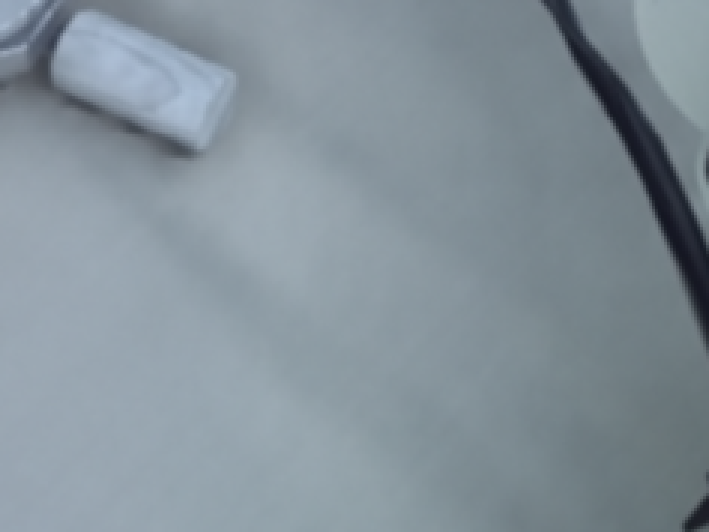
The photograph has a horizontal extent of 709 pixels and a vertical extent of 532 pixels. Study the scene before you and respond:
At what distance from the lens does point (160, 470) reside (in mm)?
467

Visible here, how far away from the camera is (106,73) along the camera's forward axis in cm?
49.1

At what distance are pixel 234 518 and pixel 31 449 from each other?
36 mm

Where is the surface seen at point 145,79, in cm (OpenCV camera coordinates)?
(-3.6, -3.2, 48.9)

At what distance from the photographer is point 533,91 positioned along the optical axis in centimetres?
50.9

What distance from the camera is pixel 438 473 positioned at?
0.47 meters

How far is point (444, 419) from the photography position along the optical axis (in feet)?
1.55

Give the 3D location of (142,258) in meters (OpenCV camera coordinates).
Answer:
(-0.037, -0.001, 0.488)

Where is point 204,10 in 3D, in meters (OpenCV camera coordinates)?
(-0.027, -0.047, 0.516)

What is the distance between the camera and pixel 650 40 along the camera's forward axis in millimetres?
384

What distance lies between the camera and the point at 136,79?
1.605 feet

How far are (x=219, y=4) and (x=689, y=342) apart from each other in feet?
0.35

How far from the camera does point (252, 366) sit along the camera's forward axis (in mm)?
478

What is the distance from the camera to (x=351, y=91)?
50.7 centimetres
